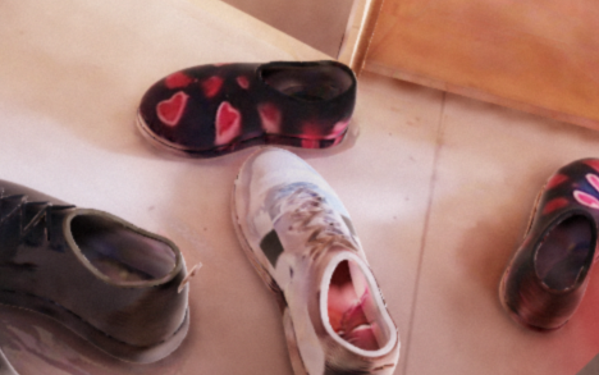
50 centimetres: is the black shoe at column 79, row 286 farther than that from the camera? Answer: Yes.
200 centimetres: is point column 287, row 22 farther than that from the camera? Answer: No.
100 centimetres: is point column 175, row 306 farther than that from the camera? Answer: No.
40 centimetres: is point column 414, row 72 farther than that from the camera? Answer: Yes.
40 centimetres: is point column 59, row 315 farther than that from the camera? Answer: Yes.
